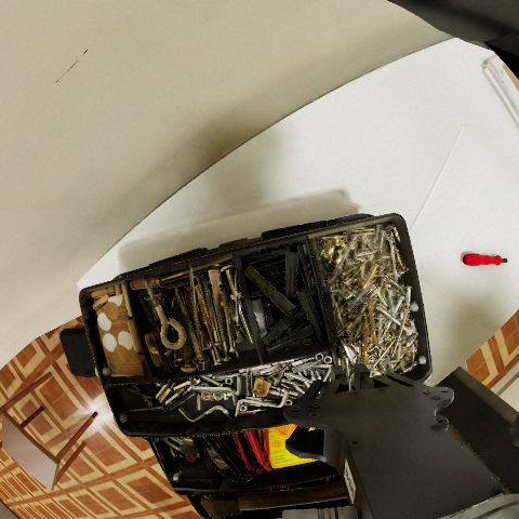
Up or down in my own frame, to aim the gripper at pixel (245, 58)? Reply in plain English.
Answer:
In the end effector's frame, the vertical direction toward pixel (245, 58) is up.
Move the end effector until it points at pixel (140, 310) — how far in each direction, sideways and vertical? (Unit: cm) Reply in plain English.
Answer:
17.1 cm left and 3.9 cm up, then it's aligned.
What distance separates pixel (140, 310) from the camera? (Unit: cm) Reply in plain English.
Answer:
Estimated at 22.4 cm.
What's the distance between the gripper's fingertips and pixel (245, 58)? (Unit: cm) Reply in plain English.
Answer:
Roughly 27.9 cm.
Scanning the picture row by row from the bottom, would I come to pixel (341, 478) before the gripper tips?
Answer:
Yes.
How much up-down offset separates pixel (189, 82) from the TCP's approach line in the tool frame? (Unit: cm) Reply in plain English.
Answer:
It's 23.3 cm up.
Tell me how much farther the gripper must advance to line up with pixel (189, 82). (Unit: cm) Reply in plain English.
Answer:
0.7 cm or so.
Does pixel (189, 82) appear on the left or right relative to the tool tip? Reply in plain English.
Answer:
Left, no doubt.
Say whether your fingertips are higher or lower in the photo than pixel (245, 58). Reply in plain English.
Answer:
In the photo, the fingertips appear lower than pixel (245, 58).
